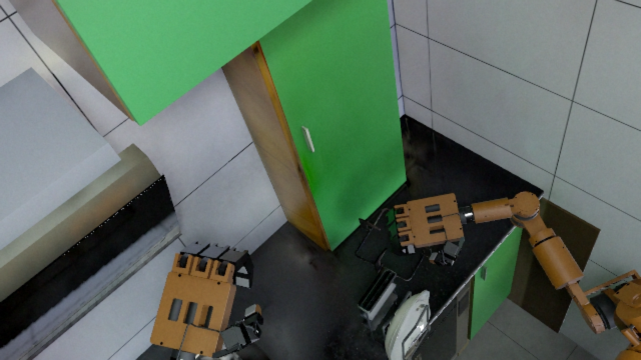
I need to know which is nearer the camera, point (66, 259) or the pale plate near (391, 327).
Point (66, 259)

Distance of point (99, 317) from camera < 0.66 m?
No

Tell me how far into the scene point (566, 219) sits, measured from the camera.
About 1.64 m

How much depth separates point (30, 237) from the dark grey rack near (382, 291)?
About 0.54 m

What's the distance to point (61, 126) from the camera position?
About 0.83 m

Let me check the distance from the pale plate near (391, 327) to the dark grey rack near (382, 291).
About 0.09 m

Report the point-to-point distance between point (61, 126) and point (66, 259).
About 0.21 m

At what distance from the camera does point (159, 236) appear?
About 1.17 m

